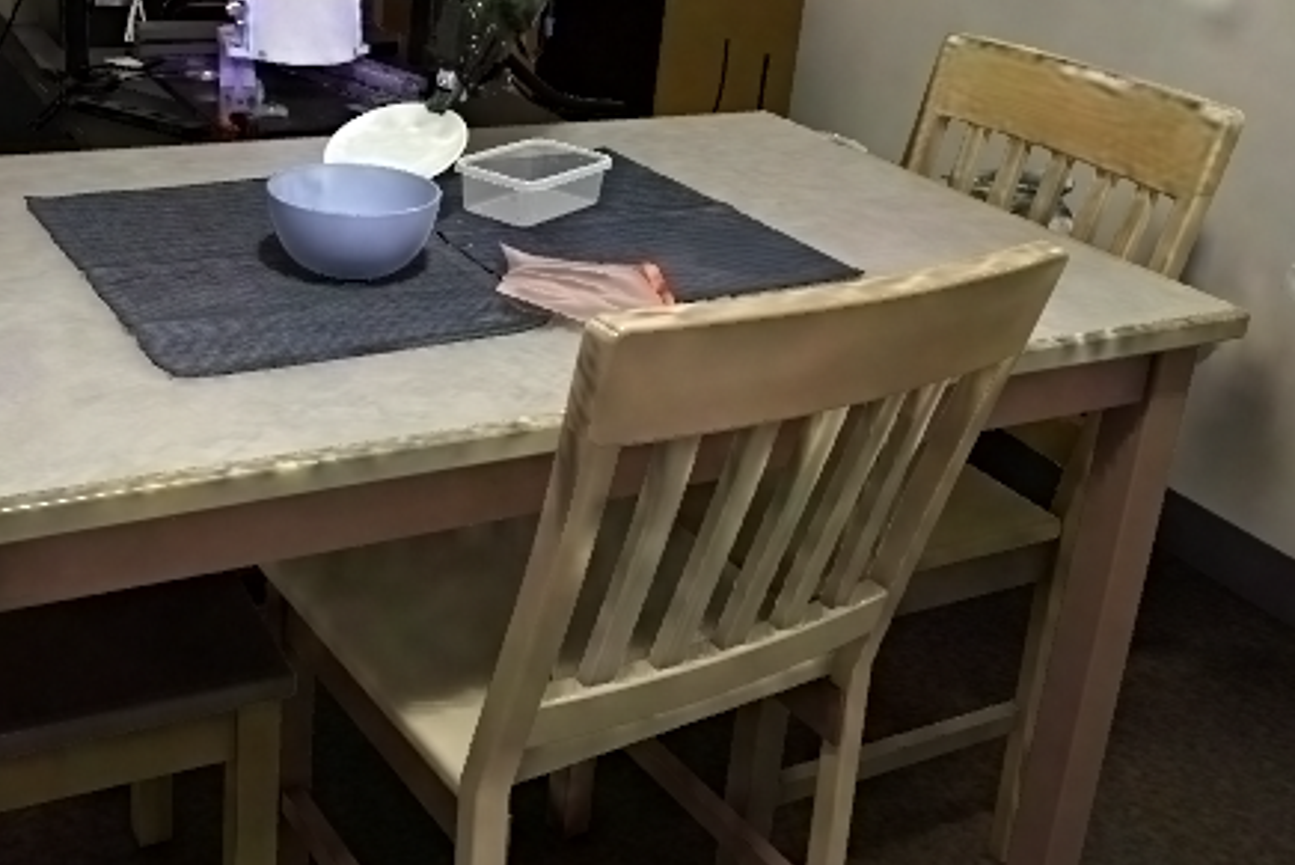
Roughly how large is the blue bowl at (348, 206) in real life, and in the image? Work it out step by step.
True span ≈ 13.3 cm
Opposite edges: (273, 222), (433, 222)
Apparent span = 433 − 273 = 160 px
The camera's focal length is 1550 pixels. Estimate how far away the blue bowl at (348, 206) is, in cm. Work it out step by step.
Distance = focal length × true span / apparent span = 1550 × 13.3 / 160 = 128.8 cm
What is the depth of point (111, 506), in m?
0.95
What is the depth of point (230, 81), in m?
1.84
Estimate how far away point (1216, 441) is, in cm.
245.0
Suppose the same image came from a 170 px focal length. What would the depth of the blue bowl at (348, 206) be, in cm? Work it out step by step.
Distance = focal length × true span / apparent span = 170 × 13.3 / 160 = 14.1 cm
